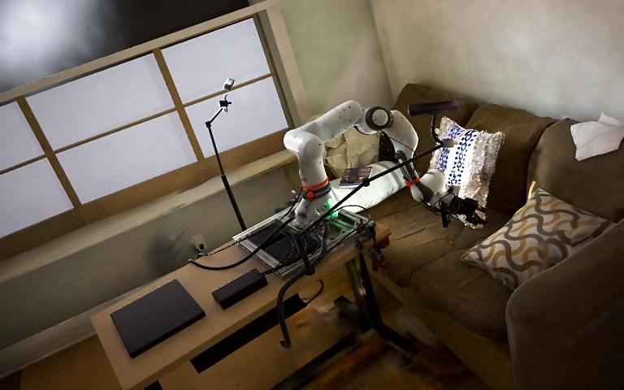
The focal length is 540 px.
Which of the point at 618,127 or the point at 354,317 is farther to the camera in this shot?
the point at 354,317

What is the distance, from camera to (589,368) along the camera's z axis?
1876 mm

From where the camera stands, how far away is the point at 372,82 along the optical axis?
149.28 inches

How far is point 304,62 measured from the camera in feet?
11.700

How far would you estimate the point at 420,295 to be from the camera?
2273mm

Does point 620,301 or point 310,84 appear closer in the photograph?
point 620,301

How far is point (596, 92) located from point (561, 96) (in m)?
0.193

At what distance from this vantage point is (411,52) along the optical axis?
341.1cm

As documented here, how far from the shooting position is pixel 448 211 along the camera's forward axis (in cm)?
235.6

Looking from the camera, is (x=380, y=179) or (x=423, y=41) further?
(x=423, y=41)

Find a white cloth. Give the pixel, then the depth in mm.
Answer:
[602,135], 2094 mm

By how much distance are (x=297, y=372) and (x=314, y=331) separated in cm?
41.7

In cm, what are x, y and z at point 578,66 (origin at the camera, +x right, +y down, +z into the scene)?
(112.5, -54.3, 228.8)

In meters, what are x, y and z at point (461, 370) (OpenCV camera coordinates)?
(0.664, 0.784, 2.418)

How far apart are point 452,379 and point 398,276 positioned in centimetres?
50.7

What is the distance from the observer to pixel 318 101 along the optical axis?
3685 mm

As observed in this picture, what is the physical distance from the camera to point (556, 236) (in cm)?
199.4

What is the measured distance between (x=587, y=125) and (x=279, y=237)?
1355 mm
